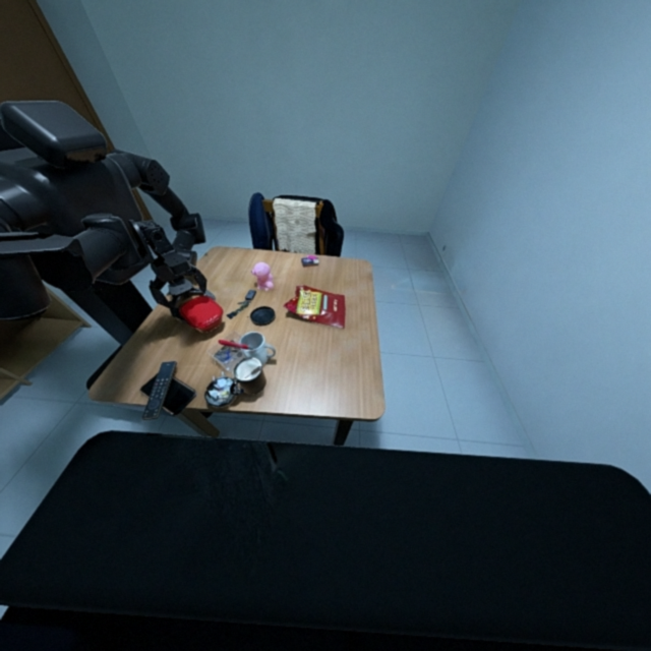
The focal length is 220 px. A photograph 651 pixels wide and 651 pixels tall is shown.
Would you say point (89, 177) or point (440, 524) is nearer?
point (440, 524)

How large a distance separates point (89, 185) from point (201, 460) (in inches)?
32.17

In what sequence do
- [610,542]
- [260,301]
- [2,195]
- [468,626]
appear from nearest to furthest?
1. [468,626]
2. [2,195]
3. [610,542]
4. [260,301]

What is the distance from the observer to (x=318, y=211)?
1.264m

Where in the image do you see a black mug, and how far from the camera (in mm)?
(240, 368), 674 mm

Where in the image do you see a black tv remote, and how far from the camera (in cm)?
(160, 397), 64.6 cm

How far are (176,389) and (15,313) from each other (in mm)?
385

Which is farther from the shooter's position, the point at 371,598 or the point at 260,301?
the point at 260,301

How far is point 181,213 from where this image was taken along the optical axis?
3.366ft

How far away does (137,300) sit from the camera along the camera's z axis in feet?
3.420

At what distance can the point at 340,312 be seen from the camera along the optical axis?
35.94 inches

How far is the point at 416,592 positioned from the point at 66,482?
86.7cm

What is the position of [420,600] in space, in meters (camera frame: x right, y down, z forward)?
(0.197, 0.569, 0.456)

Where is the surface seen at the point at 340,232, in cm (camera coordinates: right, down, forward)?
(8.9, -56.0, 133.0)

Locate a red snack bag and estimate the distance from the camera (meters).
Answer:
(331, 311), 0.900 meters

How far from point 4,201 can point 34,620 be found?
0.919 m

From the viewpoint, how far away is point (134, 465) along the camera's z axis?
1.933ft

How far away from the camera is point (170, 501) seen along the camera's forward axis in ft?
1.781

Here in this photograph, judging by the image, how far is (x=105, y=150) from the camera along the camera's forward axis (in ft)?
1.927

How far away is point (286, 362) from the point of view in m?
0.770
